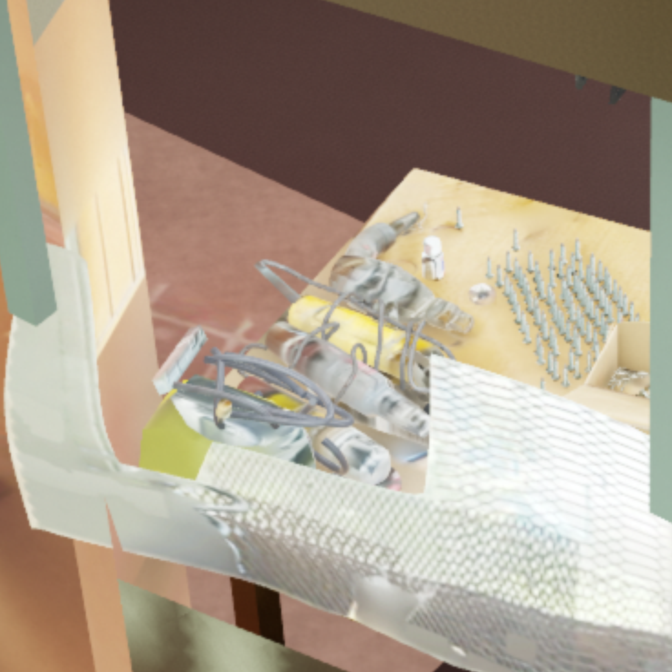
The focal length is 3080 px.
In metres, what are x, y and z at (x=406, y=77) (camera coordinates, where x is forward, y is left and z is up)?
(6.384, -0.145, 0.534)

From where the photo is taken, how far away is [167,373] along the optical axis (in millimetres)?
4192

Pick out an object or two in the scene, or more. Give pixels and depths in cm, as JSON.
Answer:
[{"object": "power tool equipment", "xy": [409, 377], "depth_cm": 443.0}]

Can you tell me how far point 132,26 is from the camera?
6589 mm

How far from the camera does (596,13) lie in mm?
3211

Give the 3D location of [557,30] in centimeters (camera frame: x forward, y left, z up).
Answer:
(325.3, -23.3, 32.1)

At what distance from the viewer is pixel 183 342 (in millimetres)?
4290

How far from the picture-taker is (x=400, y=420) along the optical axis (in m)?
4.39

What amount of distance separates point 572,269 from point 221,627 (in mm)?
860

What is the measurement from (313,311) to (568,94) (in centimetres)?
187.9

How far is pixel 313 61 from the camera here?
6449 millimetres

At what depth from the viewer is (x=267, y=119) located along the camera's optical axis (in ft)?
20.69

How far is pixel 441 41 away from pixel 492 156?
412mm

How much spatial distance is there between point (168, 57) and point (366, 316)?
2.06m

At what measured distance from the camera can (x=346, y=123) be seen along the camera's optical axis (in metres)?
6.28
